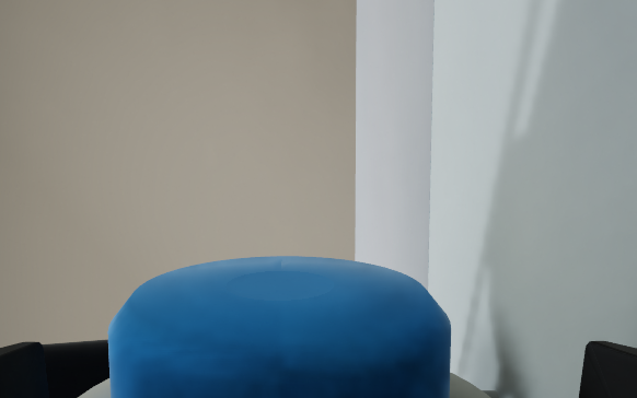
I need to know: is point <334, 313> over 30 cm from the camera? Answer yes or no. No.
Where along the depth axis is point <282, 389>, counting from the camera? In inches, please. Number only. 3.7
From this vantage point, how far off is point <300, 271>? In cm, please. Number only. 13.3
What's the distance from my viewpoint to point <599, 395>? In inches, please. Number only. 3.9
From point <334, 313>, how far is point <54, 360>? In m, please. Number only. 0.183
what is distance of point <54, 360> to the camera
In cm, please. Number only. 25.4
